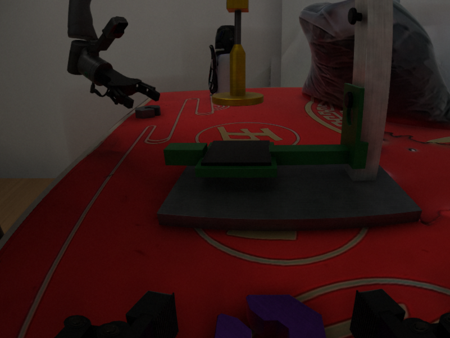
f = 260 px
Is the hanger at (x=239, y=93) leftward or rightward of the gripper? Left, I think.
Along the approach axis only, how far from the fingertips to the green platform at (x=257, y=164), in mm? 112 mm in the pointing direction.
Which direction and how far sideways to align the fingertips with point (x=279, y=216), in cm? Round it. 1 cm right to line up with point (x=279, y=216).
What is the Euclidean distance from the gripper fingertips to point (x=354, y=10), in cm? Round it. 20 cm from the fingertips.
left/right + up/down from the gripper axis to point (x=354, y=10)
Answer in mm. You'd move 69 mm right and 162 mm up.
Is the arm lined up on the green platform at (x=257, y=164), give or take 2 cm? no
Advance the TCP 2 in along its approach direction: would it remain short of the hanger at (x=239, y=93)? yes
